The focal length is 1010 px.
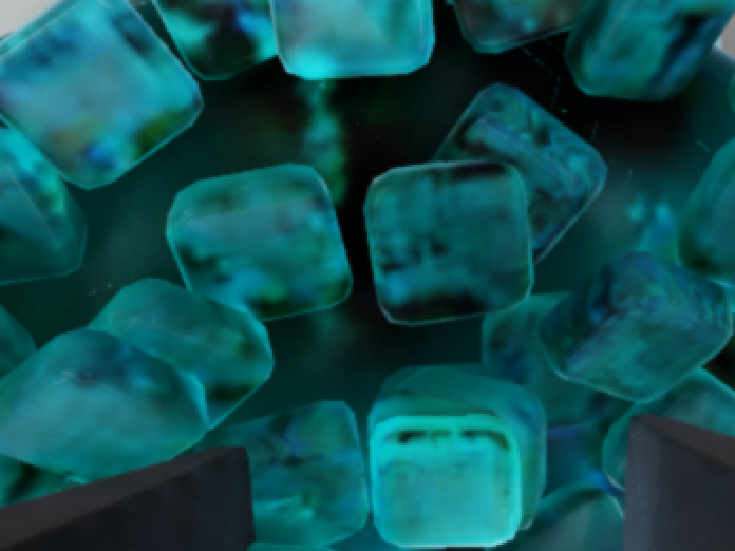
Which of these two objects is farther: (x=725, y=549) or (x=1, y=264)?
(x=1, y=264)

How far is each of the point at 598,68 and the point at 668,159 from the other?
0.02 meters

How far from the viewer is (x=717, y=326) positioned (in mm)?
98

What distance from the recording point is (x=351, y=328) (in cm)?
11.1

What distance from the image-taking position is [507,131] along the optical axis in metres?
0.10

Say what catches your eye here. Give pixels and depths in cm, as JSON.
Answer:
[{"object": "turquoise block", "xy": [440, 473], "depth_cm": 10.2}]

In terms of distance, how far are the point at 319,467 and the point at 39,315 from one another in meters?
0.04

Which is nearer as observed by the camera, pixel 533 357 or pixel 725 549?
pixel 725 549

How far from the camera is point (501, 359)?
4.24 inches

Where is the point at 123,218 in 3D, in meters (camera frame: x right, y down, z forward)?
(-0.026, -0.006, 0.111)

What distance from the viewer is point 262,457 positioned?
0.10 m

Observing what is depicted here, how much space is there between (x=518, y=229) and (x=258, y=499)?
0.121 feet

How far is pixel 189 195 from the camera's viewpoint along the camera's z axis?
0.334ft

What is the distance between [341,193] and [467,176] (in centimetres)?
1.7

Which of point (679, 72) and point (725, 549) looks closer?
point (725, 549)

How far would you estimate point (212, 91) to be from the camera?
0.375 feet

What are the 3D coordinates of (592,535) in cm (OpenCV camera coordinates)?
(2.5, 2.9, 11.1)

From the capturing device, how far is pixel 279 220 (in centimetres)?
10.1
